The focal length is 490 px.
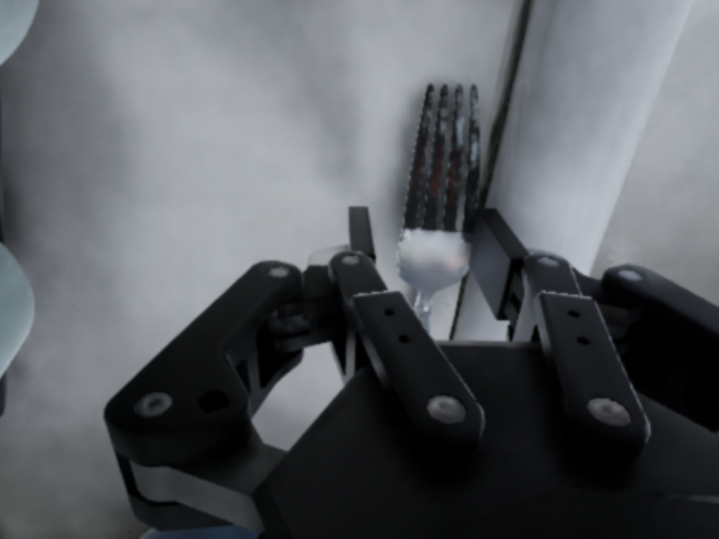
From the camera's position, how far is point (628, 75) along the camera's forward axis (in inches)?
5.61

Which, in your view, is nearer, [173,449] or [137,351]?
[173,449]

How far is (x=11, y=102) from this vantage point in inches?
6.80

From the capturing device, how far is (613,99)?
14.6 cm

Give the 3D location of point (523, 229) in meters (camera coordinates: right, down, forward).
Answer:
(0.056, -0.014, 0.170)

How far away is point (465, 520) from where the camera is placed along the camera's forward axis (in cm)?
6.7

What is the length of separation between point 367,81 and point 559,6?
2.35 inches

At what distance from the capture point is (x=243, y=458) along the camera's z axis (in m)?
0.082

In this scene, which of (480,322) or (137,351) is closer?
(480,322)

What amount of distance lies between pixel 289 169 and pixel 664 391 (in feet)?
0.438

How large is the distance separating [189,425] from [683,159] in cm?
39.8

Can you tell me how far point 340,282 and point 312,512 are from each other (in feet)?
0.190

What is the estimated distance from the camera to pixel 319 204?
0.614 ft

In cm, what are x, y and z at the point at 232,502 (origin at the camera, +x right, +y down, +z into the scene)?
(-2.1, 3.8, 7.8)

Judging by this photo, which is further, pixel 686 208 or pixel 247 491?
pixel 686 208

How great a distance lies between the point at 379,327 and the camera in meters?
0.094

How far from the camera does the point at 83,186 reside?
0.188 m

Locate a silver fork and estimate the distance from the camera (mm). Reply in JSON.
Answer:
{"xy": [424, 265], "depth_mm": 178}
